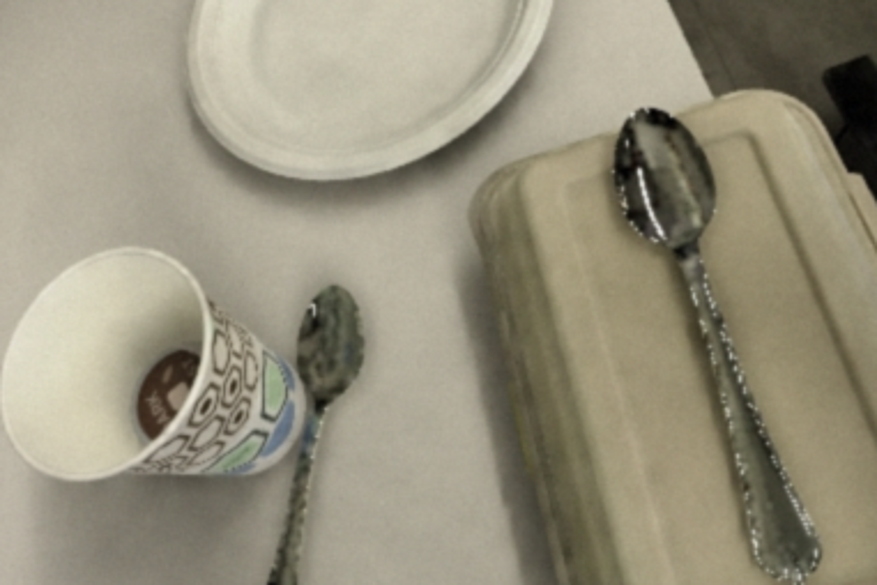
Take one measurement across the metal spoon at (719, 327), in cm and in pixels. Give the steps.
Physical span: about 17.0 cm
Edge pixels: (637, 110), (812, 571)
Apparent span = sqrt((812 - 637)^2 + (571 - 110)^2) = 493 px
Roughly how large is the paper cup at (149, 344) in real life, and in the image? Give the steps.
Physical span: about 8.7 cm
Edge pixels: (145, 248), (155, 474)
Apparent span = sqrt((155 - 145)^2 + (474 - 248)^2) = 226 px
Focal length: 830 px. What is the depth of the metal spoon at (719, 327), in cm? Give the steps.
Distance = focal length * physical span / apparent span = 830 * 17.0 / 493 = 28.6 cm
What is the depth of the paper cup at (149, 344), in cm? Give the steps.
Distance = focal length * physical span / apparent span = 830 * 8.7 / 226 = 32.0 cm
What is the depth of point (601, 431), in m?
0.29
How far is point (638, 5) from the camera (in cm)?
44.9
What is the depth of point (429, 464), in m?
0.38
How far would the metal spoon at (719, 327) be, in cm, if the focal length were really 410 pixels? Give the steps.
Distance = focal length * physical span / apparent span = 410 * 17.0 / 493 = 14.1 cm
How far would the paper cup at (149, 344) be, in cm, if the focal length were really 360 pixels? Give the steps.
Distance = focal length * physical span / apparent span = 360 * 8.7 / 226 = 13.9 cm
